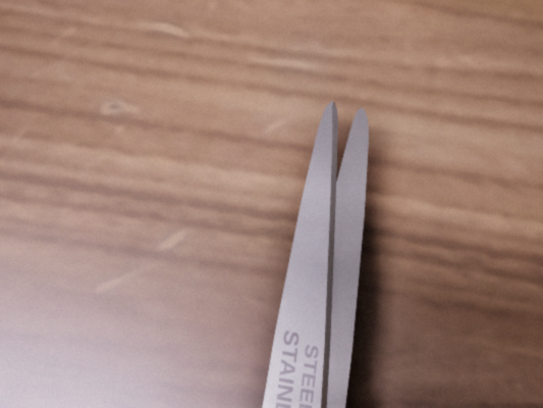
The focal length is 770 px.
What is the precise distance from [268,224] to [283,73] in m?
0.038

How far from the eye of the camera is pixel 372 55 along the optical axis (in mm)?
190

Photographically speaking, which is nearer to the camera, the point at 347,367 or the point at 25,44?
the point at 347,367

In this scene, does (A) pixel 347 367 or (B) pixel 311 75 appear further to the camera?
(B) pixel 311 75

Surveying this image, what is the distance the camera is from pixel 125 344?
0.173m

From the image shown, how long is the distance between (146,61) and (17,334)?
71 millimetres

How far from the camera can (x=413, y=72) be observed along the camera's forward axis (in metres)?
0.189

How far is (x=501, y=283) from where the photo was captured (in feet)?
0.584

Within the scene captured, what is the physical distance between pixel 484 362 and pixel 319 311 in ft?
0.142

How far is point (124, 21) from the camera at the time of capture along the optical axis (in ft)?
0.624

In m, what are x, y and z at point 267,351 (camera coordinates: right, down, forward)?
(-0.001, 0.033, 0.173)

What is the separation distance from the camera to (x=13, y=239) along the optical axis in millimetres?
177

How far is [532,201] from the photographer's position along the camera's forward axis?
0.183 m

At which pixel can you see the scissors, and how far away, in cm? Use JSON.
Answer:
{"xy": [329, 260], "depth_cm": 16.3}

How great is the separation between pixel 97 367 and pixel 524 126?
0.380 feet

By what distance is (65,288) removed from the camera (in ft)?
0.575

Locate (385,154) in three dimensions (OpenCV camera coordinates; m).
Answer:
(0.028, -0.012, 0.184)

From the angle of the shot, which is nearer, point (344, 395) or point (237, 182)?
point (344, 395)
